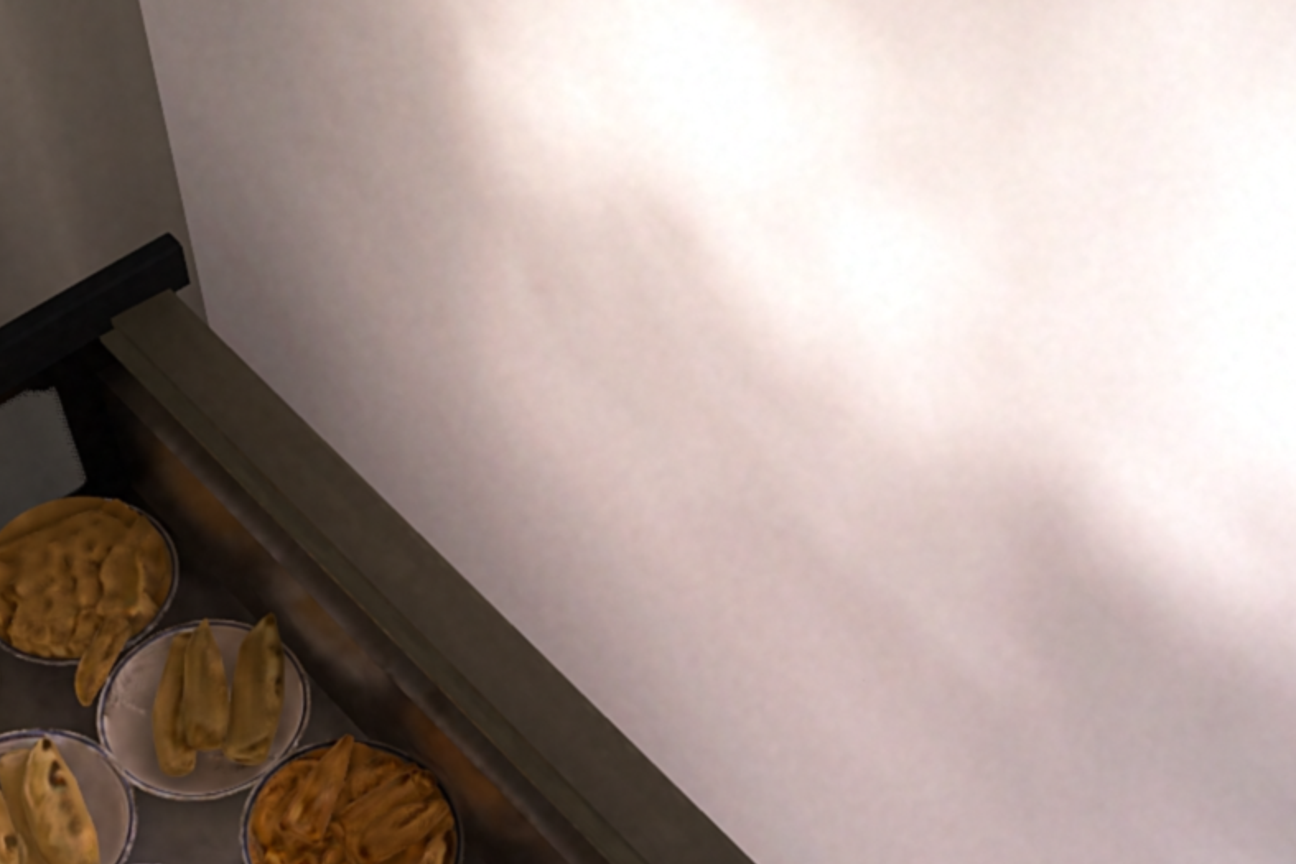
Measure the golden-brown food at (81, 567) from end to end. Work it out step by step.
Actual size ~ 12.7 cm
Edges: (21, 650), (127, 505)
Apparent size = sqrt((127 - 21)**2 + (650 - 505)**2) = 180 px
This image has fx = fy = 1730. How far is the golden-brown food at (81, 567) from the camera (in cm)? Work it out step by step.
Distance = focal length * actual size / apparent size = 1730 * 12.7 / 180 = 122.1 cm
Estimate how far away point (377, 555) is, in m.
1.059
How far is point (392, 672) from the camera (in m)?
1.079
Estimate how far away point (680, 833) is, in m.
0.975
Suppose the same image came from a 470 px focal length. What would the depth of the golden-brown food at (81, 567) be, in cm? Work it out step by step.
Distance = focal length * actual size / apparent size = 470 * 12.7 / 180 = 33.2 cm
